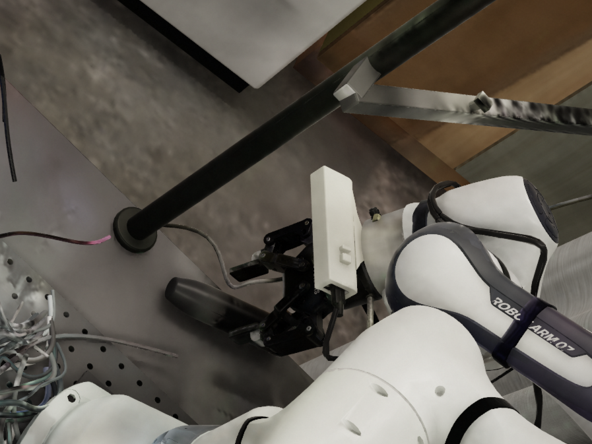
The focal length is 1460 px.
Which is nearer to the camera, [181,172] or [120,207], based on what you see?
[120,207]

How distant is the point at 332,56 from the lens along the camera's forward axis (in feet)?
9.215

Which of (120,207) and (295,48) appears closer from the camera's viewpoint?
(120,207)

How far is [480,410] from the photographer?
3.569 ft

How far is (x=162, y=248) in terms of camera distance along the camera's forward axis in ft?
5.155

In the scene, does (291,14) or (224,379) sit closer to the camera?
(224,379)

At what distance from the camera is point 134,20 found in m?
2.765

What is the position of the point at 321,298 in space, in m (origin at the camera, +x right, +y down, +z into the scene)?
(0.026, 0.077, 1.469)

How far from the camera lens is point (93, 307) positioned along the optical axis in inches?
58.59

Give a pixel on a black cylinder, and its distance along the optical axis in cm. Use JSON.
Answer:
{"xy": [206, 303], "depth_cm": 153.0}

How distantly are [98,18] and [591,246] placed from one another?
3.830ft

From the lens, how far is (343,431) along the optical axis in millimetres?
1060

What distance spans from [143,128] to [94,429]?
141.4 cm

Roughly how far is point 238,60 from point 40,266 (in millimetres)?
1283

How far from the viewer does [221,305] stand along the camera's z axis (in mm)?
1538

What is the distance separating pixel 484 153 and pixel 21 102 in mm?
1490

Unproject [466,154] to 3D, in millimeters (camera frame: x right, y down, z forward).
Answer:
(337, -133, 2890)

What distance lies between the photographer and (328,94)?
129.7 cm
